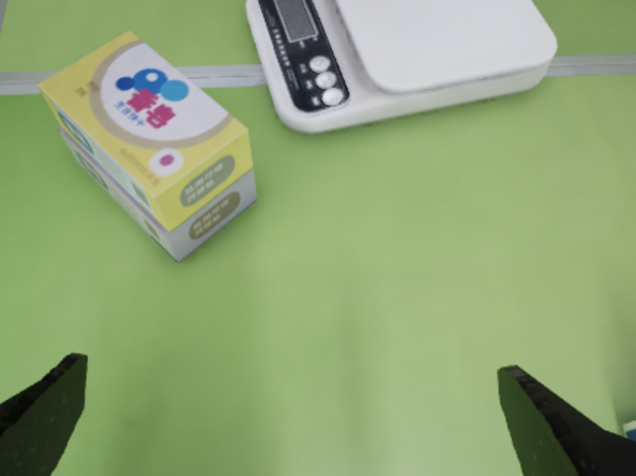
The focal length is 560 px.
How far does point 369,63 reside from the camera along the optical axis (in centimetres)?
34.8

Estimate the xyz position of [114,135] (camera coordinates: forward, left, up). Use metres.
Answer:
(0.270, 0.098, 0.050)

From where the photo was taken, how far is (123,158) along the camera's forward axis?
0.866 feet

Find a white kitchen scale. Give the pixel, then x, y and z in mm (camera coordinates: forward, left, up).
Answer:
(341, 62), at (366, -16, 117)

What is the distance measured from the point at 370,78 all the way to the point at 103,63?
0.157m

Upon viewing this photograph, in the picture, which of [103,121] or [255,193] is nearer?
[103,121]

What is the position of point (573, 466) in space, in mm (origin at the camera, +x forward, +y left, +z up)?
(82, -37, -33)

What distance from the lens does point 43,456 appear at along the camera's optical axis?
101 millimetres

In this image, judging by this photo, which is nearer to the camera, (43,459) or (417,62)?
(43,459)

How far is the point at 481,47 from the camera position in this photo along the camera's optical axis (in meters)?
0.357

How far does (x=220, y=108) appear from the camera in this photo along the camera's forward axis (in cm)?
27.9

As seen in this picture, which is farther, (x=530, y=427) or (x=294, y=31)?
(x=294, y=31)

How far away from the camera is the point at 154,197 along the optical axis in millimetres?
255

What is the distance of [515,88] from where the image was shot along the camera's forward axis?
0.370 metres

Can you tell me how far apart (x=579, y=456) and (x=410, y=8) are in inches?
13.65

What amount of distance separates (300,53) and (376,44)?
2.01 inches

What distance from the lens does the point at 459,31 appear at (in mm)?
363
